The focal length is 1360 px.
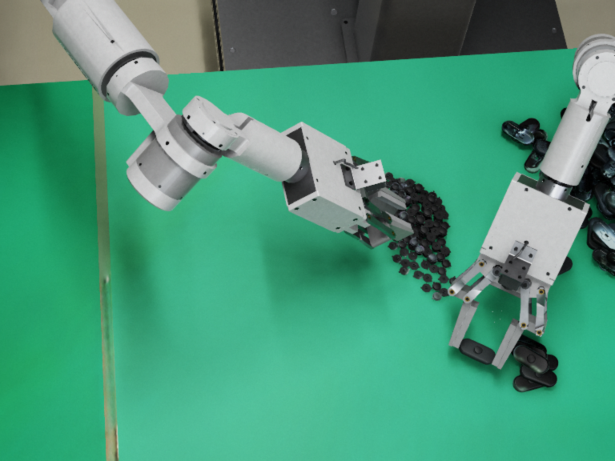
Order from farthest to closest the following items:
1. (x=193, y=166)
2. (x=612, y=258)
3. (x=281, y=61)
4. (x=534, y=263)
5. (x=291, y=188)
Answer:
(x=281, y=61)
(x=612, y=258)
(x=534, y=263)
(x=291, y=188)
(x=193, y=166)

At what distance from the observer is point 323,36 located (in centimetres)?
221.1

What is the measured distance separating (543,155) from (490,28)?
21.71 inches

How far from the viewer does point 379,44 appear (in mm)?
2022

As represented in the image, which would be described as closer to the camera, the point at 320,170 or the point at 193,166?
the point at 193,166

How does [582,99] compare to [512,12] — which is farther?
[512,12]

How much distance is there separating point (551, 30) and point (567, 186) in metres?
0.818

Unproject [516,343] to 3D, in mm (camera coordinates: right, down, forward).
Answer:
(248, 135, 1615)

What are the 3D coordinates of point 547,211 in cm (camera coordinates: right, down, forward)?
(26.5, -2.1, 149.7)

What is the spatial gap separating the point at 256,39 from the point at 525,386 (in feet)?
2.778

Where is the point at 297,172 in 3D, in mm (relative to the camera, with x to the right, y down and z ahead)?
(-10, -60, 1396)

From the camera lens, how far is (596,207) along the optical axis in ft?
5.661

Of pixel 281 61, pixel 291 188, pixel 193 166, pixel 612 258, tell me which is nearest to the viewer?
pixel 193 166

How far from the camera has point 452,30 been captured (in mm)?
2008

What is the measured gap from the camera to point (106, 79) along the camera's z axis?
134.6 centimetres

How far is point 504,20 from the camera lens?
2253 mm

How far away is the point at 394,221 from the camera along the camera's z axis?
1.541 metres

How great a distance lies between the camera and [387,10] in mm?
1947

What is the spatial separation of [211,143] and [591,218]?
24.58 inches

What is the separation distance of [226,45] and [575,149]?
0.862 metres

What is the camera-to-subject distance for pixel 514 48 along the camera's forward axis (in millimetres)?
2228

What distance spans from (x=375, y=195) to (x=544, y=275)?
0.688 ft

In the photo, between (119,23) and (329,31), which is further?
(329,31)
